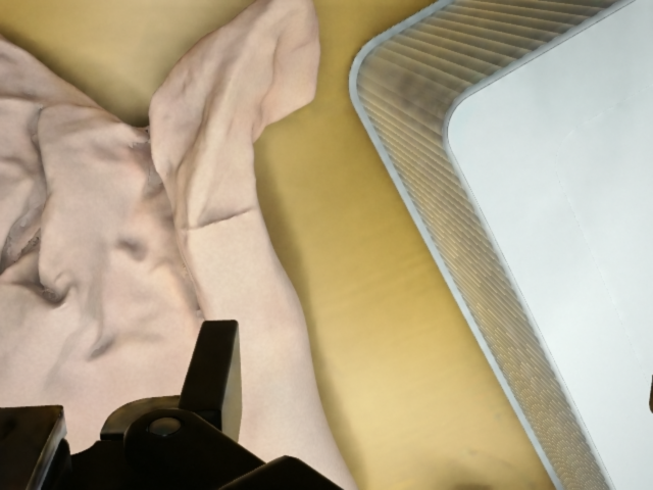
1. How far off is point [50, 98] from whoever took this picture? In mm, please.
394 millimeters.
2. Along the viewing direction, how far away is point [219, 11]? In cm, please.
42.2 centimeters.
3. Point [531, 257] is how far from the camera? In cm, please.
31.2 centimeters.
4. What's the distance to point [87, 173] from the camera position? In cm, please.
37.7 centimeters.
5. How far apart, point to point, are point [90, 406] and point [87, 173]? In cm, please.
11.6 centimeters.
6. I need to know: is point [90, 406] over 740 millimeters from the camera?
Nope.
